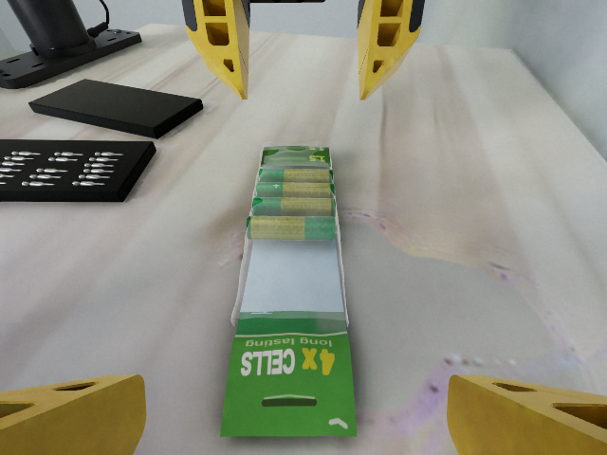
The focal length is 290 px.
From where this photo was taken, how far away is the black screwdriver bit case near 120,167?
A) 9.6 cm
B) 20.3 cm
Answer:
B)
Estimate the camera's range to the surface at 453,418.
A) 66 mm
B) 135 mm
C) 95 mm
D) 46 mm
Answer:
A)
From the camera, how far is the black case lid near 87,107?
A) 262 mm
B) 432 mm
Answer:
A)
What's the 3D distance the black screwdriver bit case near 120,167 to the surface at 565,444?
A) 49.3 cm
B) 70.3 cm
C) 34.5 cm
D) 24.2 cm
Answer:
D)
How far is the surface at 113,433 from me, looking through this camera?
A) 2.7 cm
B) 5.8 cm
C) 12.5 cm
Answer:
B)
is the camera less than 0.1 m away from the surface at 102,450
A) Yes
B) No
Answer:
A)
